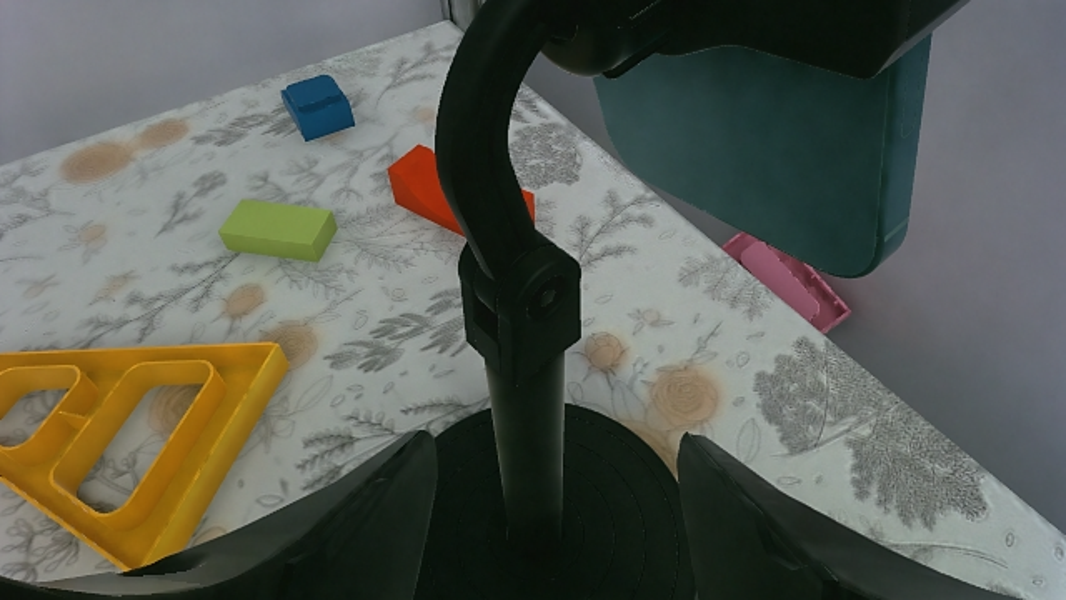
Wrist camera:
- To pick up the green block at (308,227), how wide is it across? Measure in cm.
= 2.8
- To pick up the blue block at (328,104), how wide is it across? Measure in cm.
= 3.5
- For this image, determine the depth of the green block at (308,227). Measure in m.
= 0.328
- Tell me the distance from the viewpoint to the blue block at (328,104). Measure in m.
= 0.391
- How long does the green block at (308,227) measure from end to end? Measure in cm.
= 5.3
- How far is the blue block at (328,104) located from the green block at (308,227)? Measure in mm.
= 102
